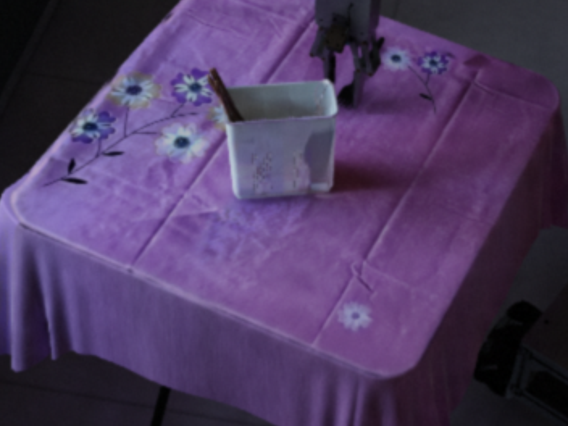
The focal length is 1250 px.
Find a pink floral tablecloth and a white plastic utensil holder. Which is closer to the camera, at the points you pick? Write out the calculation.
Pink floral tablecloth: at (480, 142), depth ≈ 184.4 cm
White plastic utensil holder: at (307, 129), depth ≈ 164.7 cm
Comparison: 164.7 < 184.4
Closer: white plastic utensil holder
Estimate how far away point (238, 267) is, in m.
1.67
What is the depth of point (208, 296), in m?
1.64
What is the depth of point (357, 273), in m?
1.68
